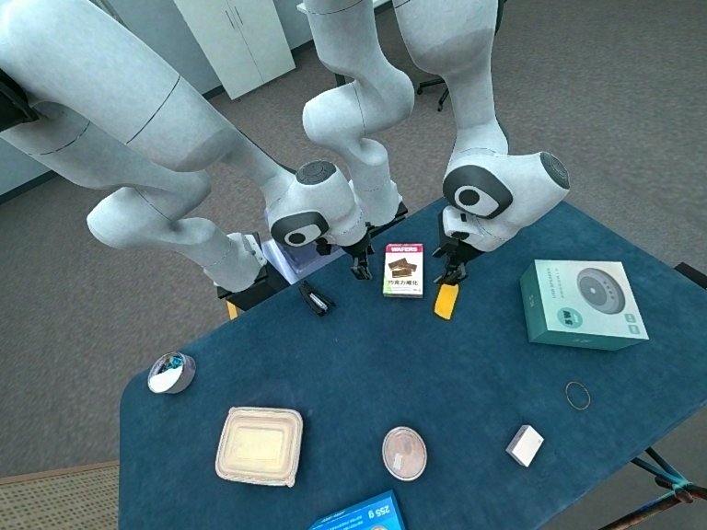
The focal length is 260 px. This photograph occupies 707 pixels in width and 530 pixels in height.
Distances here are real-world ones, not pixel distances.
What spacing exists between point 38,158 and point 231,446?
61.1cm

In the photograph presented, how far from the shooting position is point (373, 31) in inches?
17.26

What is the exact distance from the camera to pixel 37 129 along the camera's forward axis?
0.345 meters

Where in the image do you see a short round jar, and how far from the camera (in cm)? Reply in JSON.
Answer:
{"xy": [186, 381], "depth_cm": 69.0}

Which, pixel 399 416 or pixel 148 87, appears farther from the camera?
pixel 399 416

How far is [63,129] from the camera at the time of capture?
14.30 inches

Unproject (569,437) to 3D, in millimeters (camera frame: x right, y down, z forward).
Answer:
(412, 329, 490)

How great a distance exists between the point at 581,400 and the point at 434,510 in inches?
14.15

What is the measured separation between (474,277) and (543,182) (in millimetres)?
350

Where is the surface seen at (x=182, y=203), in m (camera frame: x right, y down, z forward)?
(-0.373, -0.134, 0.560)

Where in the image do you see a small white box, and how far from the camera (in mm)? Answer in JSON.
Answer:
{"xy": [529, 444], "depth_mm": 472}

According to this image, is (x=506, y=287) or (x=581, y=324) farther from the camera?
(x=506, y=287)

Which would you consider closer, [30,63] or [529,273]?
[30,63]

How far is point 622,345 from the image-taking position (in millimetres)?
508

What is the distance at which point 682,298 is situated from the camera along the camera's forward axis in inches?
22.19

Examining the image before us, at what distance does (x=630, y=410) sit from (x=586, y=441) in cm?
10.5

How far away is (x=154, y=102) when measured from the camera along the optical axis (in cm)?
27.9

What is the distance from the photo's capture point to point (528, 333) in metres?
0.586

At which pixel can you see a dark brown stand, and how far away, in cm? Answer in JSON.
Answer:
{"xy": [670, 499], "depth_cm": 42.9}

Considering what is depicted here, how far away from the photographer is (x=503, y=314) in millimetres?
625
